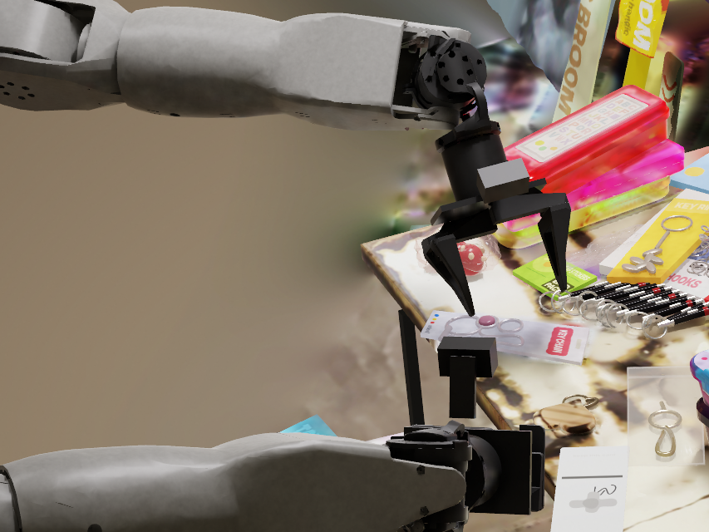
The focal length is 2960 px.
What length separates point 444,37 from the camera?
2.761m

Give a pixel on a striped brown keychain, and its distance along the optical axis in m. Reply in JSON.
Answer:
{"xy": [580, 418], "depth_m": 2.678}

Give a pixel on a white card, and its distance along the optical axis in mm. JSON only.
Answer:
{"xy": [578, 504], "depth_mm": 2568}

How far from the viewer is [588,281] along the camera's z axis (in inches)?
113.84

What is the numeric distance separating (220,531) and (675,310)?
32.66 inches

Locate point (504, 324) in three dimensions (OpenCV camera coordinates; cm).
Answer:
(14.4, 5.6, 284.2)

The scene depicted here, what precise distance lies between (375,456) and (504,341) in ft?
2.275

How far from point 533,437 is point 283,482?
0.287 m

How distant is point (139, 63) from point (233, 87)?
0.096 metres

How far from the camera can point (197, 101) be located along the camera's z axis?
2807 millimetres

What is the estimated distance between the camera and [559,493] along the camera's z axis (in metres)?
2.587

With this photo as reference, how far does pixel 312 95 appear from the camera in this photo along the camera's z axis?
275.3 centimetres

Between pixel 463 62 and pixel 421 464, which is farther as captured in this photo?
pixel 463 62

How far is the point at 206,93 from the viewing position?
279.8 cm

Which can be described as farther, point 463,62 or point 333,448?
point 463,62

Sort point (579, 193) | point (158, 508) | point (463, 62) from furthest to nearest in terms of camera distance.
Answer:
1. point (579, 193)
2. point (463, 62)
3. point (158, 508)

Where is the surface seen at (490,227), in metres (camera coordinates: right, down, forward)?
(0.127, -0.036, 2.757)

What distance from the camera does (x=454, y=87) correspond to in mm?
2726

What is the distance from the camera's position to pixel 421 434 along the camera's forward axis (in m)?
2.182
